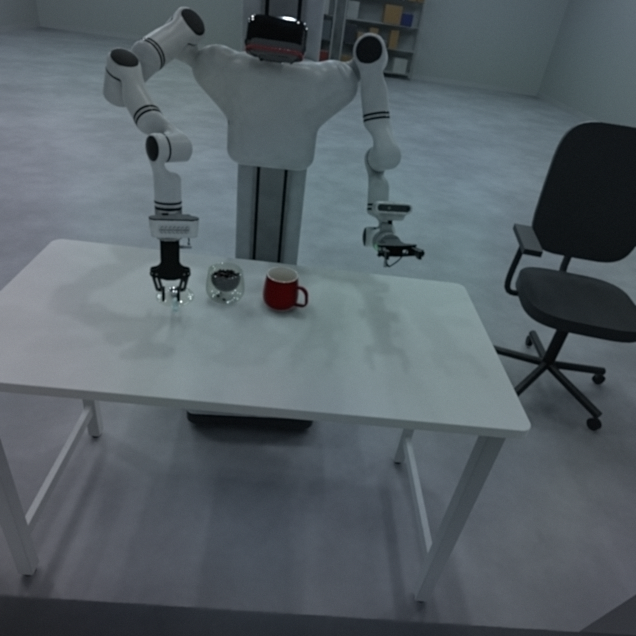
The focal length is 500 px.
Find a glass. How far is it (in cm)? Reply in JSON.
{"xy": [227, 295], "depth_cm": 123.2}
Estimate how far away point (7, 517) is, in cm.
122.2
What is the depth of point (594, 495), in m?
1.859
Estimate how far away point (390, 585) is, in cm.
147.8
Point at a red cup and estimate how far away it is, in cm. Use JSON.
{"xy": [279, 280], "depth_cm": 130.6}
